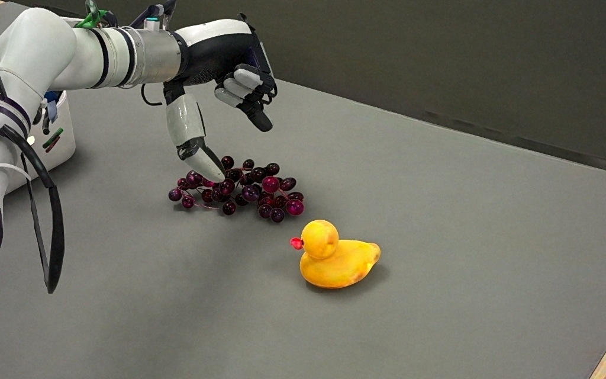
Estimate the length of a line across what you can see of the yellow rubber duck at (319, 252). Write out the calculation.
Actual span ≈ 8.7 cm
Edge pixels: (291, 239), (366, 274)
Span in the image = sqrt((366 - 291)^2 + (274 - 239)^2) = 83 px
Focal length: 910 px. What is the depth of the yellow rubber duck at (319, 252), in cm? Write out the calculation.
Depth = focal length * actual span / span in the image = 910 * 8.7 / 83 = 95.4 cm
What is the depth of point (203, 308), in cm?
95.2
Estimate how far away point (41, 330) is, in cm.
95.5
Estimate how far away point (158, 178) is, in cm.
114.9
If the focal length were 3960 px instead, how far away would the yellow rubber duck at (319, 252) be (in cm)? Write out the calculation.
Depth = focal length * actual span / span in the image = 3960 * 8.7 / 83 = 415.1 cm
